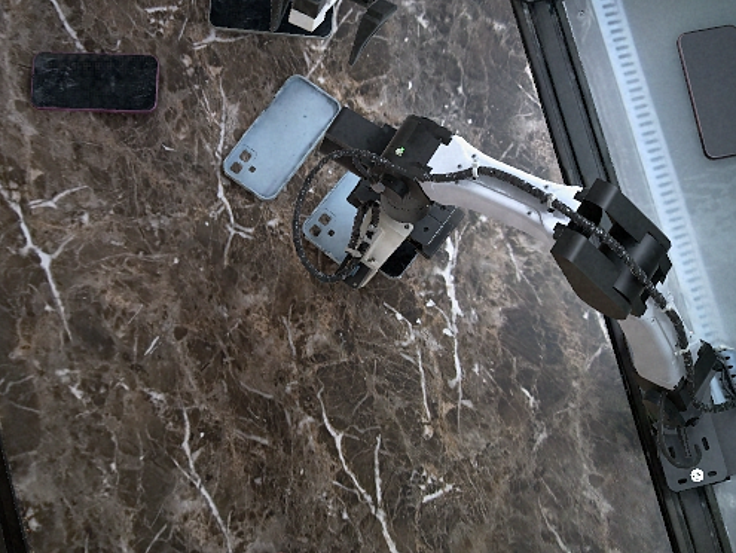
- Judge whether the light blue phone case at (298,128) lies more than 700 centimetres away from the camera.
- nope
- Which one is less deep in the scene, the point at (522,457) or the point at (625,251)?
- the point at (625,251)
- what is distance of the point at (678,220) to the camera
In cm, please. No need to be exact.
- approx. 294 centimetres
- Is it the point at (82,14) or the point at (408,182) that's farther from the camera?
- the point at (82,14)
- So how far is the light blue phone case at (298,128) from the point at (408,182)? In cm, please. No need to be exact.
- approx. 39 centimetres
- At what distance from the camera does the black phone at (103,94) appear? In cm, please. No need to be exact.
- approx. 296 centimetres
